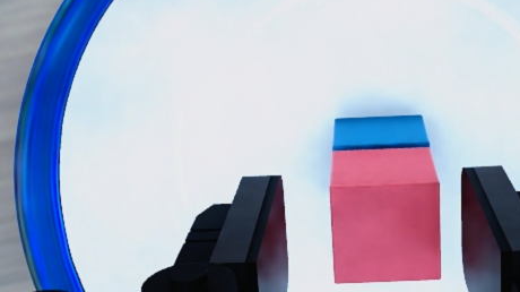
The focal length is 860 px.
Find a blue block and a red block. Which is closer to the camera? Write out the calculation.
Blue block: at (360, 135), depth ≈ 18.3 cm
Red block: at (379, 195), depth ≈ 15.8 cm
Compare the depths: 15.8 < 18.3
Answer: red block
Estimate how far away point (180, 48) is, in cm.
18.6
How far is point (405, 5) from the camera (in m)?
0.190
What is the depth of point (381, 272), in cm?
16.2
